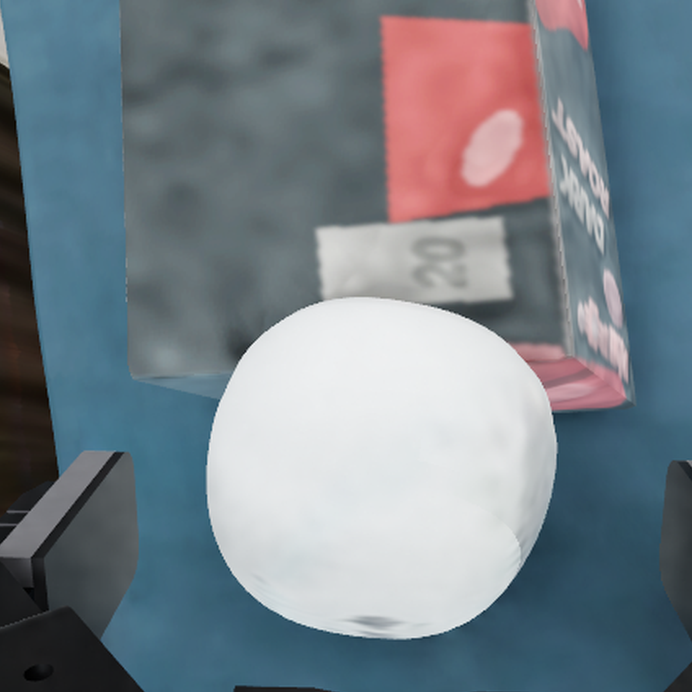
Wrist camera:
In the comparison between pixel (616, 363) and pixel (7, 598), the closer to the camera is pixel (7, 598).
Compared with pixel (100, 648), pixel (288, 292) is farther from the lens by 3.2 inches.
Of pixel (301, 292) and pixel (591, 168), the one nearer the lens is pixel (301, 292).
